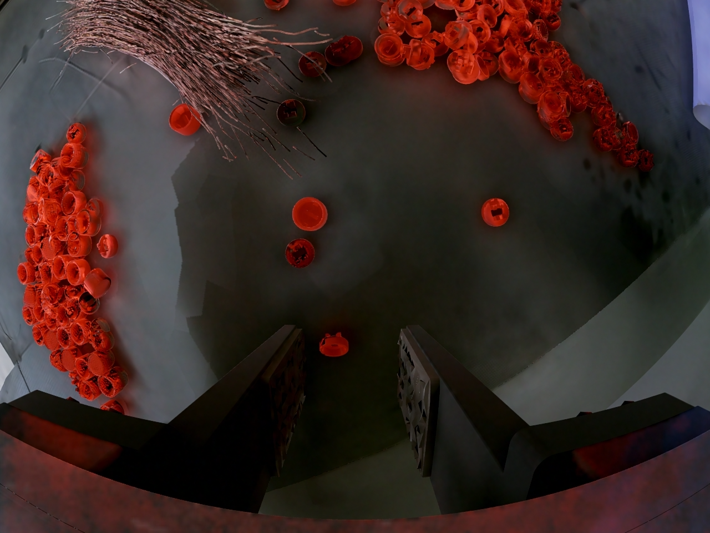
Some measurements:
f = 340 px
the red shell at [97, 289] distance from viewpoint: 5.8in
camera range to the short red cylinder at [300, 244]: 5.9in
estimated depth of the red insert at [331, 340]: 5.8in
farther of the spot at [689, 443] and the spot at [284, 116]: the spot at [284, 116]
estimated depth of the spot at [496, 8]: 5.3in
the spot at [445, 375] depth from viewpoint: 2.5in
